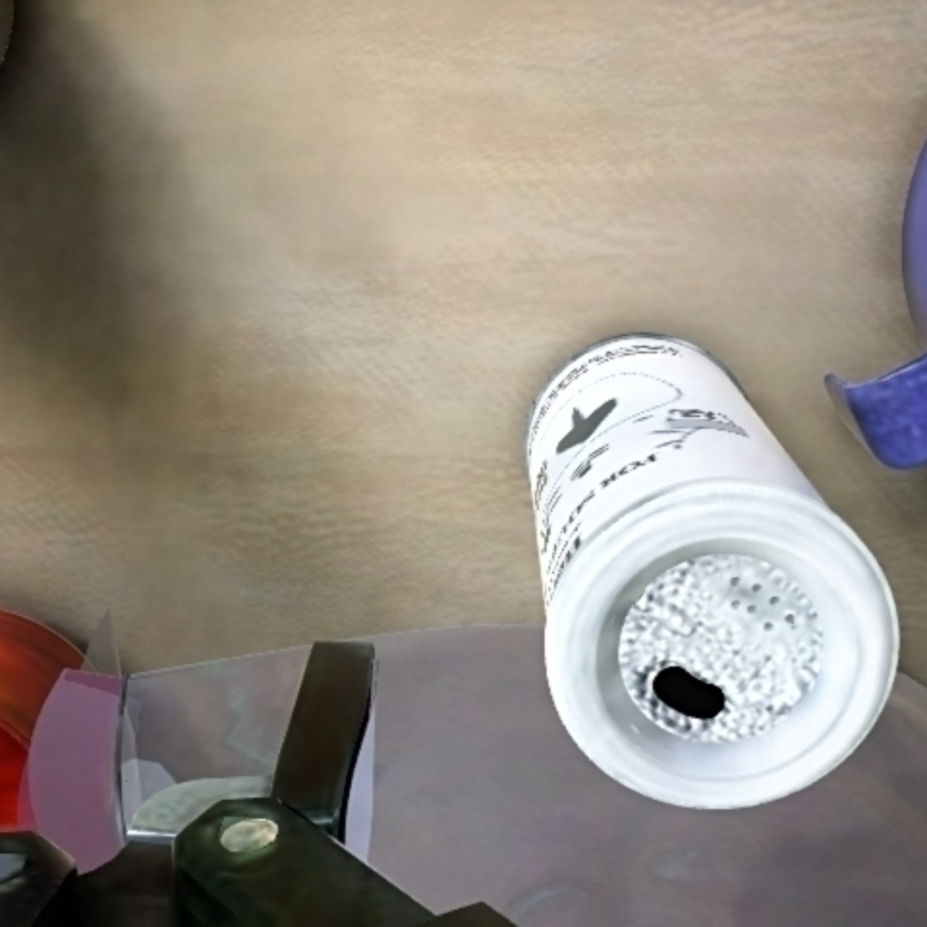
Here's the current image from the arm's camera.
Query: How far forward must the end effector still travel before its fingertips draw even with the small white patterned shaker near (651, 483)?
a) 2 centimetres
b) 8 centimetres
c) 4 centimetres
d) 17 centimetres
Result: c
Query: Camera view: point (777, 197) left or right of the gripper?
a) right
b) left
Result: a
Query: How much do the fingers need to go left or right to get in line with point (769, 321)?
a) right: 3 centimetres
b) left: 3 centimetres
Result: a
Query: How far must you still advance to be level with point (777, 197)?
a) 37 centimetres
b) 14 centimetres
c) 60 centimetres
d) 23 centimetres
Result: b
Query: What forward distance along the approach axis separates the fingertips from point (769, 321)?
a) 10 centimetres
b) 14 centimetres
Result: b
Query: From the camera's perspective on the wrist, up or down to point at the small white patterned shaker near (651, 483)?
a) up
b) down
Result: a
